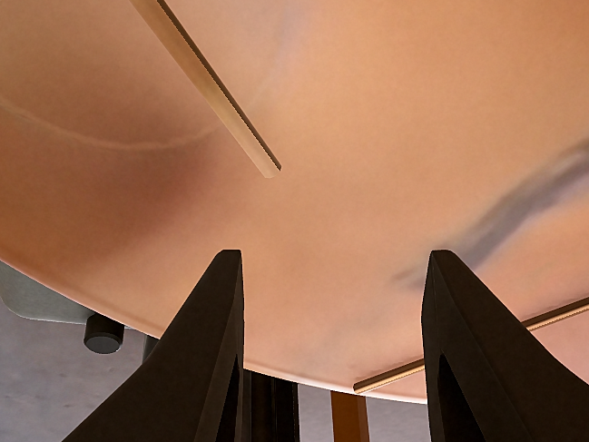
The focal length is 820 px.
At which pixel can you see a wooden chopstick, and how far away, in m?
(535, 325), 0.346 m

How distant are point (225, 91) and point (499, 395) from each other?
77 mm

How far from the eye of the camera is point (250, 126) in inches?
5.74

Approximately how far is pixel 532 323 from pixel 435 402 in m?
0.25

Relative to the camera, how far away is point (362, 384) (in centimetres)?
38.2

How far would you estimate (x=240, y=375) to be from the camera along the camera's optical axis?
115mm

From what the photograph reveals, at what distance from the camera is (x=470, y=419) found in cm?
10.8

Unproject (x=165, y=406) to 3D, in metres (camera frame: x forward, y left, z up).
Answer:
(0.077, 0.012, -0.017)

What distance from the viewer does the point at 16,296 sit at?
32.89 inches

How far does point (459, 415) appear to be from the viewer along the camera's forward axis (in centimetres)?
10.8

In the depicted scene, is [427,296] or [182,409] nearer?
[182,409]

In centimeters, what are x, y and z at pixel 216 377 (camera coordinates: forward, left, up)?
(8.6, 0.8, -1.6)

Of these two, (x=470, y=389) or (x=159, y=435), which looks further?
(x=470, y=389)

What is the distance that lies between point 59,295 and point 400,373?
542mm

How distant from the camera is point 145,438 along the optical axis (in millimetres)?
72

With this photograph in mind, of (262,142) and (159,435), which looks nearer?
(159,435)

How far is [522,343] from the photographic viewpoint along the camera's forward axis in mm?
89

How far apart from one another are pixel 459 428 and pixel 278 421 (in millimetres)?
571
